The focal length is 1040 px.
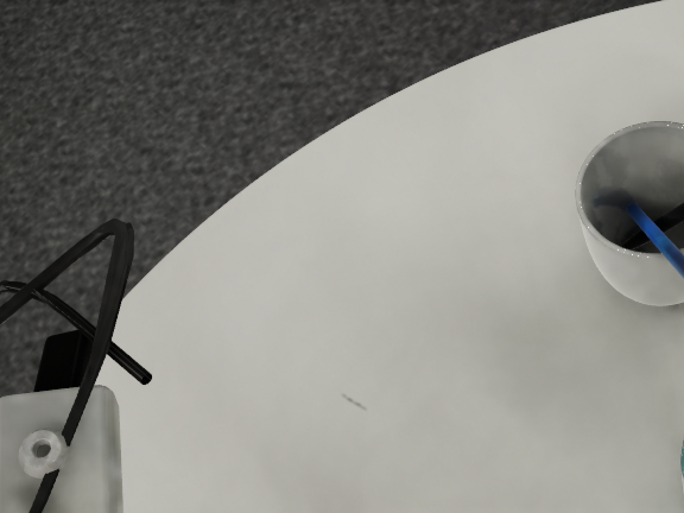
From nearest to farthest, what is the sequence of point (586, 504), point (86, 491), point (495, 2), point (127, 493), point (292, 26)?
point (86, 491)
point (586, 504)
point (127, 493)
point (495, 2)
point (292, 26)

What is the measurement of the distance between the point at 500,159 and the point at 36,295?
1.404ft

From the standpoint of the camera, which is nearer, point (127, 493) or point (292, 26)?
point (127, 493)

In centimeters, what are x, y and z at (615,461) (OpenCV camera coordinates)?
(16.6, 12.4, 62.3)

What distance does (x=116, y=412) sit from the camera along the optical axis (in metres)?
0.361

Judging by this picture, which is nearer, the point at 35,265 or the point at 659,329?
the point at 659,329

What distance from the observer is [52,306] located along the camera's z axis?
38.4cm

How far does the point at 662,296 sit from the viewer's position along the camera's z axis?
616 mm

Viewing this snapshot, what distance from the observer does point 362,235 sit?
749 millimetres

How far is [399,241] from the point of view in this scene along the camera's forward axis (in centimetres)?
73.8

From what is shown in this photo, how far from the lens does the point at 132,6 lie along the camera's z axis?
2013 mm

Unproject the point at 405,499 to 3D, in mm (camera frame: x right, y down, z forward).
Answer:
(40, 153, 653)

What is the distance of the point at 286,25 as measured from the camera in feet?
6.135

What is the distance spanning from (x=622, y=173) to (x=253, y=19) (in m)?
1.355

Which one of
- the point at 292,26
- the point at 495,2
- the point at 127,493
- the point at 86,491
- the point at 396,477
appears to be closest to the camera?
the point at 86,491

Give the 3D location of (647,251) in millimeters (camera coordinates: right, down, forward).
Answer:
(199, -3, 669)

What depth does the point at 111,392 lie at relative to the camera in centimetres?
35.5

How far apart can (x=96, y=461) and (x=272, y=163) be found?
1418mm

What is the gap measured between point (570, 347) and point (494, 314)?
5.6 centimetres

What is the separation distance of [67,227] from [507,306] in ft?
4.166

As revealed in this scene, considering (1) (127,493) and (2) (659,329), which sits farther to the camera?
(1) (127,493)

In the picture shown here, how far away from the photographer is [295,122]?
176.4 centimetres

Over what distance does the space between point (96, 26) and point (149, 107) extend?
0.253 metres
